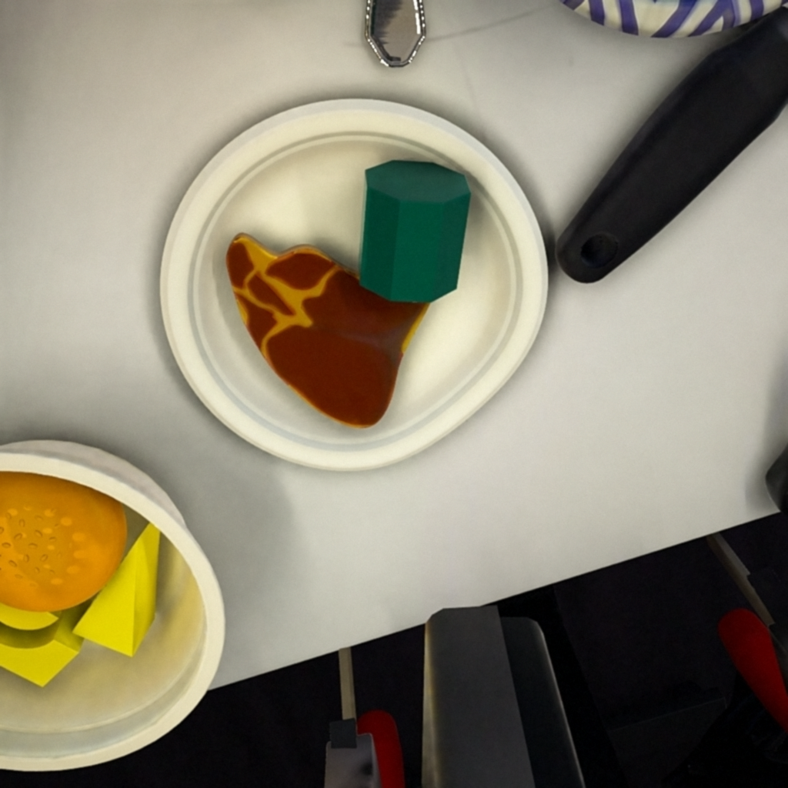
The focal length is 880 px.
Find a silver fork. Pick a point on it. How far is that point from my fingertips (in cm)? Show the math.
Where the fingertips would meet: at (483, 700), depth ≈ 8.5 cm
Silver fork: at (387, 25), depth ≈ 31.9 cm
Forward = object depth − fingertip depth = 31.9 − 8.5 = 23.4 cm
Right of the fingertips ≈ -1.1 cm
Down from the fingertips ≈ -16.3 cm
Distance = √(forward² + right² + down²) = √(23.4² + (-1.1)² + (-16.3)²) = 28.5 cm
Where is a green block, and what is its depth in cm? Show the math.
Position in the image: (431, 195)
Opposite edges: (409, 301), (419, 161)
Size in pixels = √((419 − 409)² + (301 − 161)²) = 140 px
Actual size ≈ 5.3 cm
Depth = focal length × actual size ÷ size in pixels = 880 × 5.3 ÷ 140 = 33.3 cm
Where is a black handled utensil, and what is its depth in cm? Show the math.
Position in the image: (723, 112)
Opposite edges: (652, 113), (715, 178)
Size in pixels = √((715 − 652)² + (178 − 113)²) = 91 px
Actual size ≈ 3.4 cm
Depth = focal length × actual size ÷ size in pixels = 880 × 3.4 ÷ 91 = 32.9 cm
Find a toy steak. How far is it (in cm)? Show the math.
Position in the image: (340, 329)
Opposite edges: (232, 287), (398, 369)
Size in pixels = √((398 − 232)² + (369 − 287)²) = 185 px
Actual size ≈ 7.4 cm
Depth = focal length × actual size ÷ size in pixels = 880 × 7.4 ÷ 185 = 35.2 cm
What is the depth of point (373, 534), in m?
0.414
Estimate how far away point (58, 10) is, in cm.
31.0
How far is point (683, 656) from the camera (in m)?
1.464
